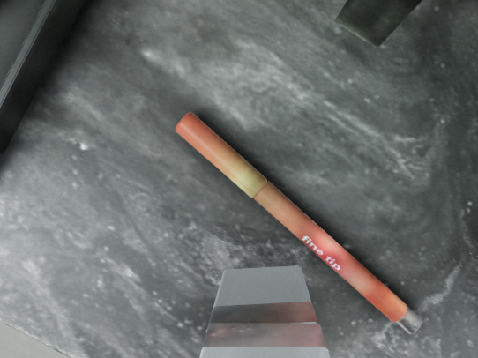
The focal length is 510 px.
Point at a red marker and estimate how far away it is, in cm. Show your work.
Location: (364, 287)
Edges: (261, 189), (417, 329)
Size in pixels = √((417 − 261)² + (329 − 189)²) = 210 px
Physical size ≈ 11.9 cm
Depth = focal length × physical size ÷ size in pixels = 510 × 11.9 ÷ 210 = 28.9 cm
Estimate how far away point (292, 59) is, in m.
0.274
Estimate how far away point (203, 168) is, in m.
0.284
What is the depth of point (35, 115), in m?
0.278
